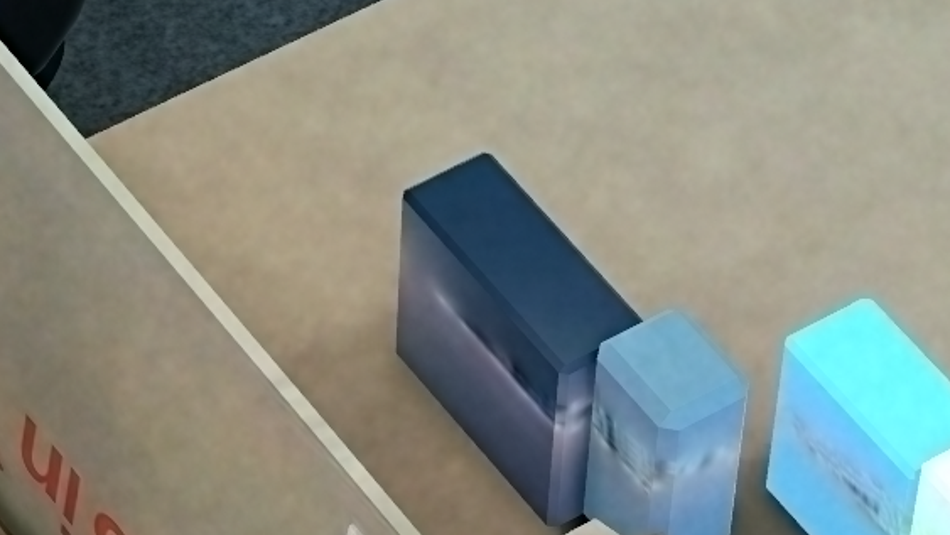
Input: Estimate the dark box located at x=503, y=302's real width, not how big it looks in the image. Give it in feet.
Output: 0.3
